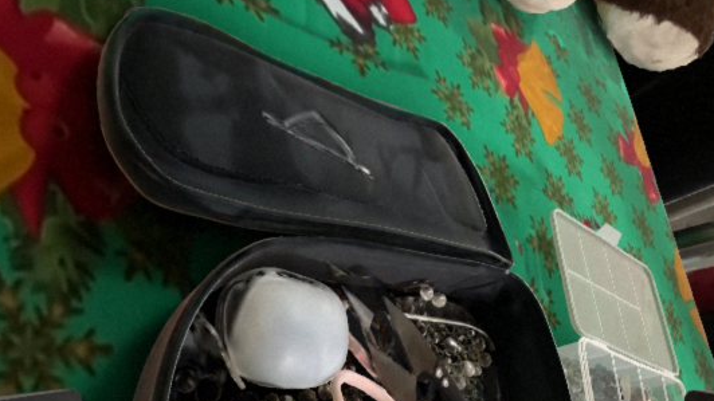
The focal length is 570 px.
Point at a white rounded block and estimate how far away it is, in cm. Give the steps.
Pixel: (269, 329)
Endpoints: (282, 269), (282, 387)
Span in the image = 387 - 269 = 118 px
True span: about 3.9 cm
Distance = focal length * true span / span in the image = 570 * 3.9 / 118 = 18.8 cm
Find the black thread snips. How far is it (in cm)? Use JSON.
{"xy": [411, 344], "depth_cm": 22.9}
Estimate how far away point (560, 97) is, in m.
0.515
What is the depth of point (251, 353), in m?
0.176
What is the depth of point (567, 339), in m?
0.374
